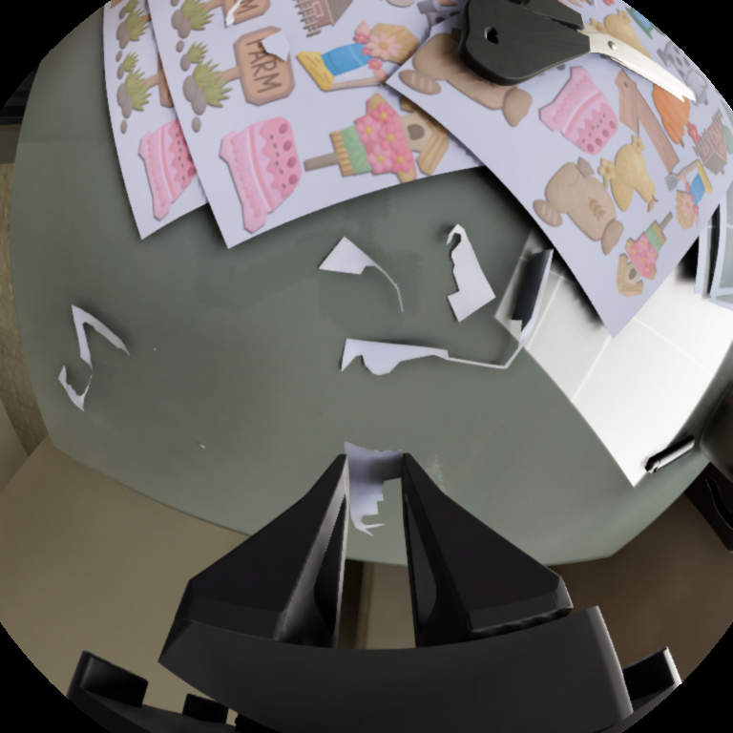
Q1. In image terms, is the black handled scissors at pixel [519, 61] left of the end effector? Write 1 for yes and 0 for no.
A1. 0

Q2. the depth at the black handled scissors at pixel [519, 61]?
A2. 69 mm

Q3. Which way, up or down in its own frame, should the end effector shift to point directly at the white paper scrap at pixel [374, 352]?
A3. up

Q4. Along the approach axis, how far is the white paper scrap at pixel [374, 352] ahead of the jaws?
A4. 60 mm

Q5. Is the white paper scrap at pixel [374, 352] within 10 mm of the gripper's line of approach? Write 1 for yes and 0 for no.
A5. 0

